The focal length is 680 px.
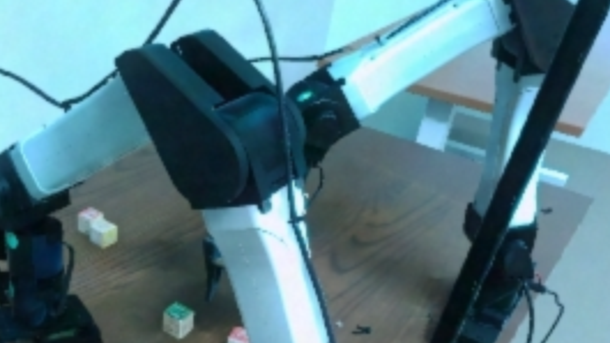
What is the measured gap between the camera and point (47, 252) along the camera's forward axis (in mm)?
627

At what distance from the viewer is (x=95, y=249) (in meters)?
1.00

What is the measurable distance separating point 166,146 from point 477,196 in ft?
1.84

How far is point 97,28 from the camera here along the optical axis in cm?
131.6

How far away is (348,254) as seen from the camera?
3.695 feet

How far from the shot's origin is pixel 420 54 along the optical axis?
775 millimetres

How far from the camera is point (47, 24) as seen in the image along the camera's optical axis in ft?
3.91

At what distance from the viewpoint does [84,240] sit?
1022 millimetres

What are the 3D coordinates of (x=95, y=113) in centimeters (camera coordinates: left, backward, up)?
(16.3, -51.9, 4.6)

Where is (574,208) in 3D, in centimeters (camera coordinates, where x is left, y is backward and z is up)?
(-49.3, -142.2, -7.9)

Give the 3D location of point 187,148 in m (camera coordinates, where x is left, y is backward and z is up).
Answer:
(0.079, -0.458, 0.016)

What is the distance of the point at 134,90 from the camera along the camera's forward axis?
464 mm

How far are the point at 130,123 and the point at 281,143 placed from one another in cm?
11.5

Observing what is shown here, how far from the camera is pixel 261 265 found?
48.6cm
